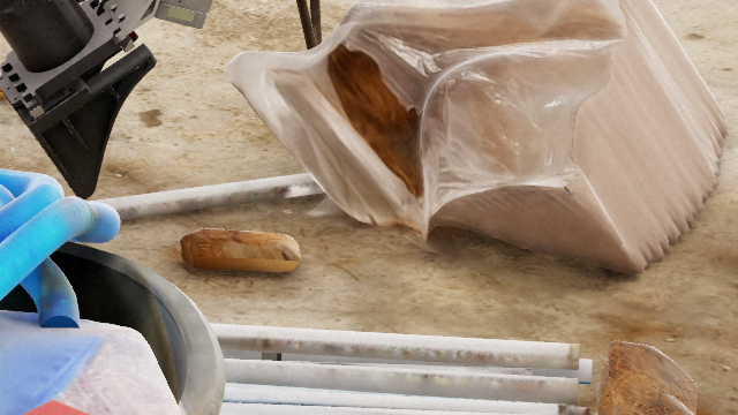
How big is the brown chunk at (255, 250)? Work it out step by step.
Physical size ≈ 8.6 cm
Opposite edges: (181, 247), (303, 252)
Apparent size = √((303 − 181)² + (252 − 247)²) = 122 px
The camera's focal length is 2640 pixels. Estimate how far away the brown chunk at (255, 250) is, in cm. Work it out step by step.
Distance from the camera = focal length × physical size ÷ apparent size = 2640 × 8.6 ÷ 122 = 186.1 cm
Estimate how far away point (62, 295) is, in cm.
136.7
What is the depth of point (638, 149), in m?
1.895
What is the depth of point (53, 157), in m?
1.858
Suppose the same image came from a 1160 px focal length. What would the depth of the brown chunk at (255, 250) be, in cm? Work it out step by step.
Distance from the camera = focal length × physical size ÷ apparent size = 1160 × 8.6 ÷ 122 = 81.8 cm
